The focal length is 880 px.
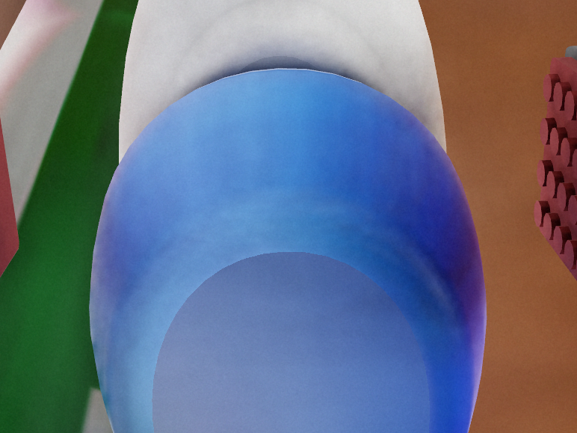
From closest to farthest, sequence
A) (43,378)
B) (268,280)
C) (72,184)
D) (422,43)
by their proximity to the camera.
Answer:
(268,280)
(422,43)
(43,378)
(72,184)

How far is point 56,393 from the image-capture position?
0.115 metres

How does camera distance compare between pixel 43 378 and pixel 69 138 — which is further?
pixel 69 138

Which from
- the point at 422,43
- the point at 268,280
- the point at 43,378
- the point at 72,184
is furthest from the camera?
the point at 72,184

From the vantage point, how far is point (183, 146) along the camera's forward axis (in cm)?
7.9

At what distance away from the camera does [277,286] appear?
73 mm

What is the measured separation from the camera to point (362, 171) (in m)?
0.074

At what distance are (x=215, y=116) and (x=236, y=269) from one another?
0.016 meters

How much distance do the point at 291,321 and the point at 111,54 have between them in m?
0.131

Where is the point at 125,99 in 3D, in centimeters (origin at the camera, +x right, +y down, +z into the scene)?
(-1.8, -1.3, 9.7)

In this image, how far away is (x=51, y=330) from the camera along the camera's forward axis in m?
0.124

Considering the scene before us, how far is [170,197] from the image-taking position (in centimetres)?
7.5

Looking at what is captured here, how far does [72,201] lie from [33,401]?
44 millimetres

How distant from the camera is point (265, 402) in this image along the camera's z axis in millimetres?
82

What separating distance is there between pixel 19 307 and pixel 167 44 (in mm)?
54

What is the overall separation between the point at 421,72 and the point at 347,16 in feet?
0.038

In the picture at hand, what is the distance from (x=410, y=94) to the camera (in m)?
0.093

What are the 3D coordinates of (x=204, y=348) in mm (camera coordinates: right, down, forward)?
(-7, 12, 77)

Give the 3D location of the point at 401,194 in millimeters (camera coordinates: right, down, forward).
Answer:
(10, -2, 75)

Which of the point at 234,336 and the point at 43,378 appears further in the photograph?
the point at 43,378

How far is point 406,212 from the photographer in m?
0.074

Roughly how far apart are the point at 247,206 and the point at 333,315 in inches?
0.51

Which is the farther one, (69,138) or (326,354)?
(69,138)
